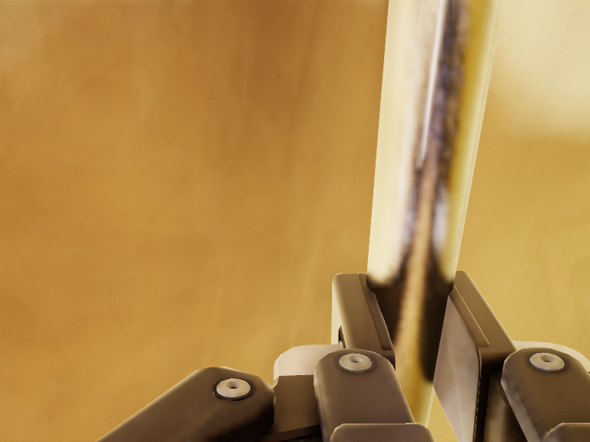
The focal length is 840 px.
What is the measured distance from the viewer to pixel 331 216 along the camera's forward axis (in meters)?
0.182

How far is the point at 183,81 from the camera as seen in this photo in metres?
0.143

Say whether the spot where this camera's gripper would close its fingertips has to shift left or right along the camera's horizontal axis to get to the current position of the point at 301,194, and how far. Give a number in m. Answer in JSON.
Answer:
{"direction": "left", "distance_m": 0.019}

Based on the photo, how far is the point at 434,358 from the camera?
0.161 meters

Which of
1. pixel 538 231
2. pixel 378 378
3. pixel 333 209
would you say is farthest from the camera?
pixel 538 231

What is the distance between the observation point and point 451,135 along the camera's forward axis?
0.132m

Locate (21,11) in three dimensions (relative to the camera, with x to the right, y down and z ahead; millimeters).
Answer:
(-40, -30, 120)

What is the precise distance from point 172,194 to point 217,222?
0.045ft

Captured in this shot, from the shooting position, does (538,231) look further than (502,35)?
Yes

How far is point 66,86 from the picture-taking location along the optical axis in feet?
0.425

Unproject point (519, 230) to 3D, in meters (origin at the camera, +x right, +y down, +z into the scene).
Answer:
(0.062, 0.003, 0.234)

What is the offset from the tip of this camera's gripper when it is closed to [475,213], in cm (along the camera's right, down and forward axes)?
(2.6, -2.1, 4.7)

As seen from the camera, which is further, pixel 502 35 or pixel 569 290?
pixel 569 290

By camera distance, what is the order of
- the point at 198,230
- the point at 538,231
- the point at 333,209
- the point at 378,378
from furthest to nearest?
the point at 538,231, the point at 333,209, the point at 198,230, the point at 378,378

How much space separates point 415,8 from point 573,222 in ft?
0.487

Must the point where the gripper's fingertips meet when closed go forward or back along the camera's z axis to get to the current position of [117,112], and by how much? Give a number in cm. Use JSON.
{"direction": "back", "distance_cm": 3.2}

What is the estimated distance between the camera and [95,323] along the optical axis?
0.155m

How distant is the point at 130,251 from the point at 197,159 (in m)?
0.021

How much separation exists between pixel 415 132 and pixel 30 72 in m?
0.060

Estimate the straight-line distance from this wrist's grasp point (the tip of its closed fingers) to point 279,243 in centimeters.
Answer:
2.8

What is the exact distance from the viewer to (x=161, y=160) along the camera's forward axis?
5.80 inches

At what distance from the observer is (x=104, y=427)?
0.169 metres

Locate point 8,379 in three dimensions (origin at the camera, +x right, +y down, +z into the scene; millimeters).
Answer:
(-51, 28, 148)

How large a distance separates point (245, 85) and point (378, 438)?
0.248ft

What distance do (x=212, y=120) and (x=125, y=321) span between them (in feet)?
0.139

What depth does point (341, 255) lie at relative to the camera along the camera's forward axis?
7.50 inches

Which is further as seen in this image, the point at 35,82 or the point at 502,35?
the point at 502,35
